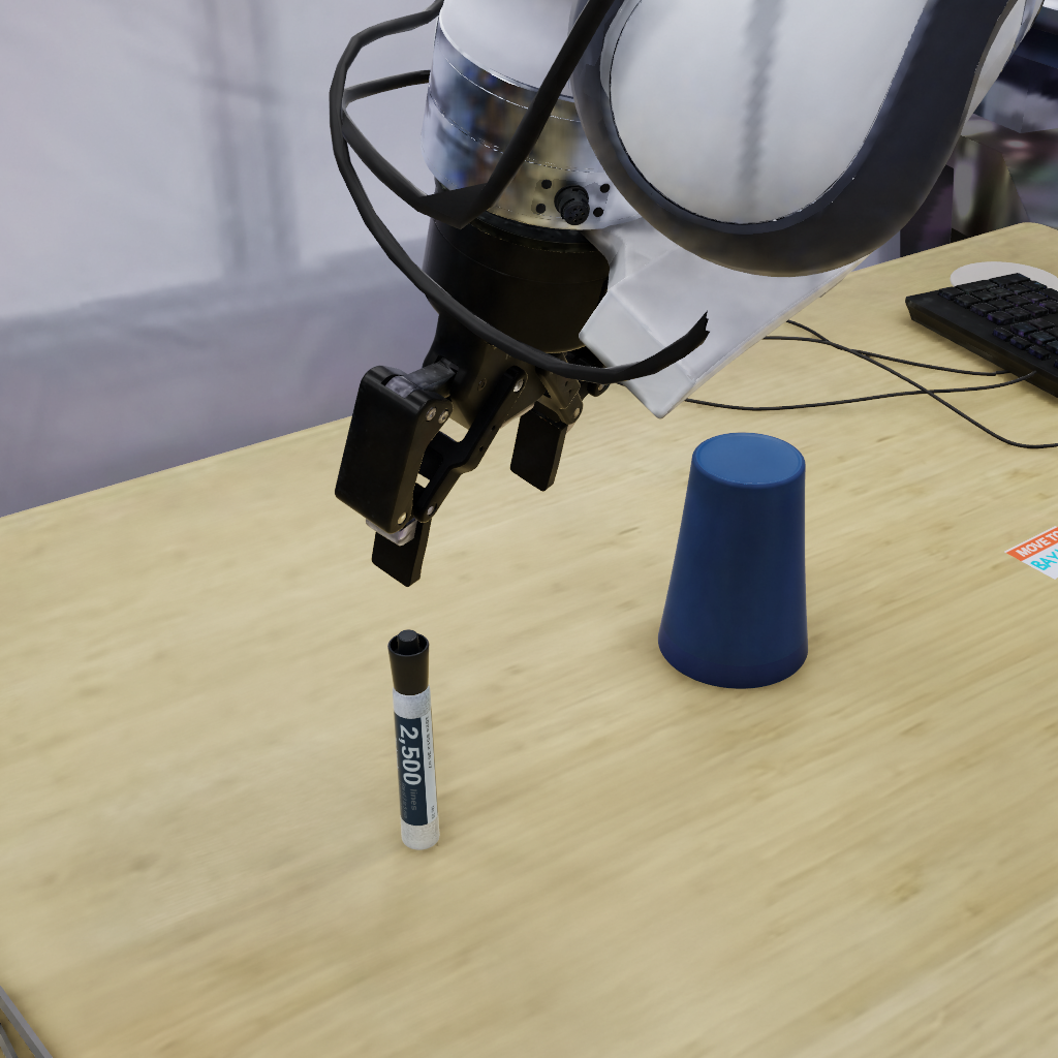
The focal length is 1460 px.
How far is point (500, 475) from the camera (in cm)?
100.3
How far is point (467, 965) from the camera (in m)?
0.64
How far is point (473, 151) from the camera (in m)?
0.48
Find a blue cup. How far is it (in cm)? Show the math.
Location: (733, 633)
Edges: (733, 433), (733, 687)
Apparent size = 687 - 433 = 254 px
True size ~ 13.9 cm
Depth = focal length * true size / apparent size = 1460 * 13.9 / 254 = 79.9 cm
